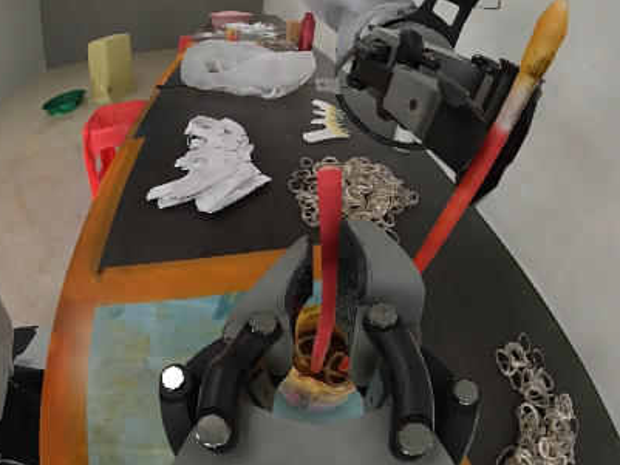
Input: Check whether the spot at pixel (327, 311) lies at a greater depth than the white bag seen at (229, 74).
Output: no
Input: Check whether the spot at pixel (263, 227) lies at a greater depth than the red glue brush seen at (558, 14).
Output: yes
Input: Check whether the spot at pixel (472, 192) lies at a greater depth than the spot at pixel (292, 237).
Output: no
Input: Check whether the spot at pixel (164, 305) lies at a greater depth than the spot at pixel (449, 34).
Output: yes
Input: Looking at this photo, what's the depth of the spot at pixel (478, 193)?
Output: 4.0 inches
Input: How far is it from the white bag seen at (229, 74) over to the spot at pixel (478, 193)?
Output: 26.6 inches
